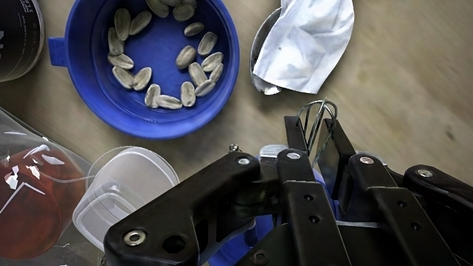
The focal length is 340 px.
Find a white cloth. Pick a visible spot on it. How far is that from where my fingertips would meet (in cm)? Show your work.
Where the fingertips would meet: pixel (306, 135), depth ≈ 17.0 cm
White cloth: pixel (319, 25), depth ≈ 22.5 cm
Forward = object depth - fingertip depth = 22.5 - 17.0 = 5.5 cm
Right of the fingertips ≈ 2.0 cm
Down from the fingertips ≈ -7.2 cm
Distance = sqrt(forward^2 + right^2 + down^2) = sqrt(5.5^2 + 2.0^2 + (-7.2)^2) = 9.3 cm
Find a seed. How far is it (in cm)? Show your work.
Position in the image: (122, 16)
Edges: (122, 8), (122, 40)
Apparent span = 40 - 8 = 32 px
Physical span ≈ 2.2 cm
Depth = focal length * physical span / apparent span = 340 * 2.2 / 32 = 23.4 cm
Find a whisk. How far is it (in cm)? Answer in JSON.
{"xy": [324, 106], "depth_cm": 14.2}
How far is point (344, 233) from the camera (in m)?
0.093
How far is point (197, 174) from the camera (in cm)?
11.0
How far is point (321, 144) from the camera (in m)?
0.163
